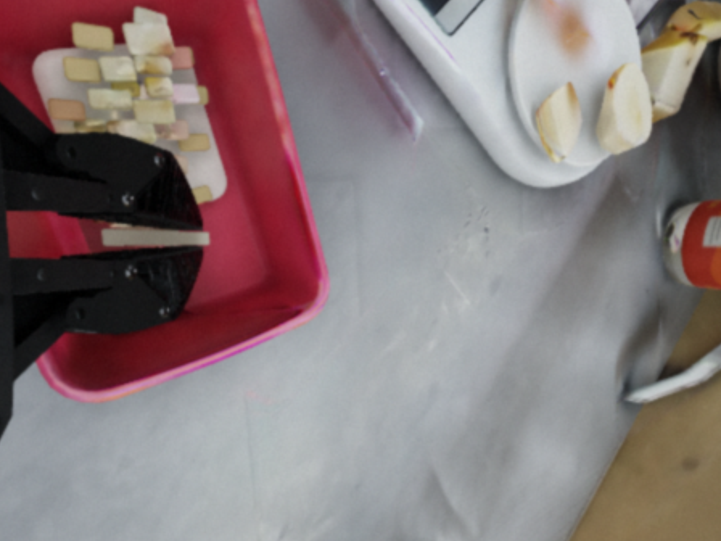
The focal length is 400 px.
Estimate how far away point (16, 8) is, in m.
0.175
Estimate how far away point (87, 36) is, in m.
0.185
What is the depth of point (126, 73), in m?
0.191
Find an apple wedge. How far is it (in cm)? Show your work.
Location: (557, 128)
Endpoints: (553, 93), (568, 154)
Size in pixels = sqrt((568 - 553)**2 + (154 - 93)**2) = 63 px
Actual size ~ 4.3 cm
Distance from the camera = focal length * actual size / size in pixels = 400 * 4.3 / 63 = 27.3 cm
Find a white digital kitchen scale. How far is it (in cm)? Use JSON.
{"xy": [543, 12], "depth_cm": 28.6}
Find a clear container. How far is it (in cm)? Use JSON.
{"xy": [700, 243], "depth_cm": 40.2}
